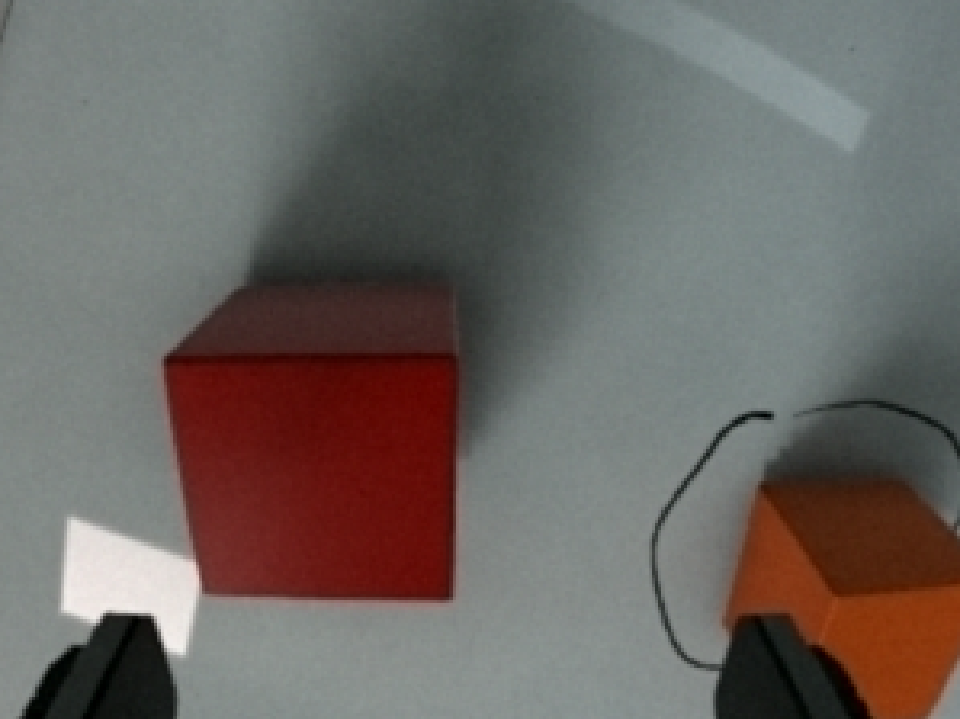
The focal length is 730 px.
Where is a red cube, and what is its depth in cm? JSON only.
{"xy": [325, 483], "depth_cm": 12.5}
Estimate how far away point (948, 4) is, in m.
0.124
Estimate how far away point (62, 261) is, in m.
0.157
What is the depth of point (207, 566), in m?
0.133
